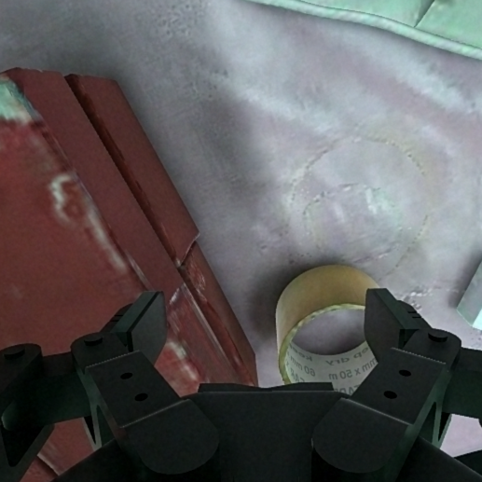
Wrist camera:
[request] Estimate depth: the surface at (342,34). Roughly is fine. Spell it out.
[reply] nine inches
[request] Estimate depth: the surface at (283,367). Roughly is fine. Spell it out.
[reply] ten inches
[request] How big is the sideways gap from the hand to the surface at (342,34), and which way? Roughly is fine. Spell it out.
[reply] right two inches
[request] Which vertical way does the arm shift, in its camera's picture, to aim straight at the surface at (283,367)?
[reply] down
